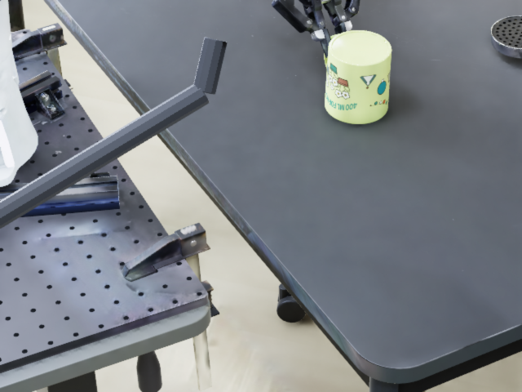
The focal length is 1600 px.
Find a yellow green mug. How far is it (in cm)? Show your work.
Location: (363, 65)
Edge pixels: (357, 30), (357, 123)
Size in pixels = 123 - 30 = 93 px
True size ≈ 12.5 cm
Distance = focal length × true size / size in pixels = 1600 × 12.5 / 93 = 215.1 cm
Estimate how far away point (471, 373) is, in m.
2.82
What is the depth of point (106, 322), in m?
1.80
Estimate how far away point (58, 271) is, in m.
1.88
